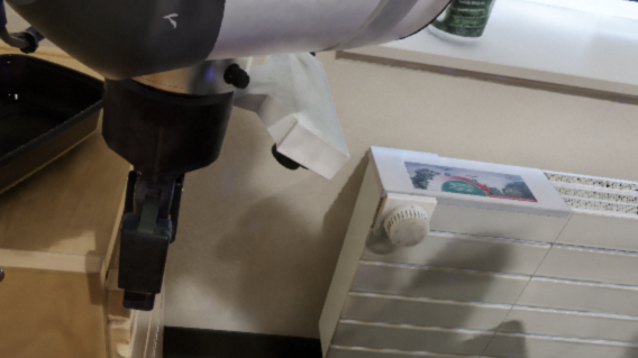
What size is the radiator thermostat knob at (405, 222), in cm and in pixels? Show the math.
True size: about 6.6 cm
Edge pixels: (400, 204), (413, 245)
Size in pixels = sqrt((413 - 400)^2 + (245 - 204)^2) = 43 px
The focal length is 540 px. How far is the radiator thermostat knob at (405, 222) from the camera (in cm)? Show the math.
Distance from the camera = focal length * true size / size in pixels = 540 * 6.6 / 43 = 82.9 cm
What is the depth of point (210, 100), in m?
0.301
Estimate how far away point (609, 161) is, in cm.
92.8
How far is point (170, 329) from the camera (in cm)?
116.5
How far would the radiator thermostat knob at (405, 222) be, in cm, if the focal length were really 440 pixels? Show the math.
Distance from the camera = focal length * true size / size in pixels = 440 * 6.6 / 43 = 67.5 cm
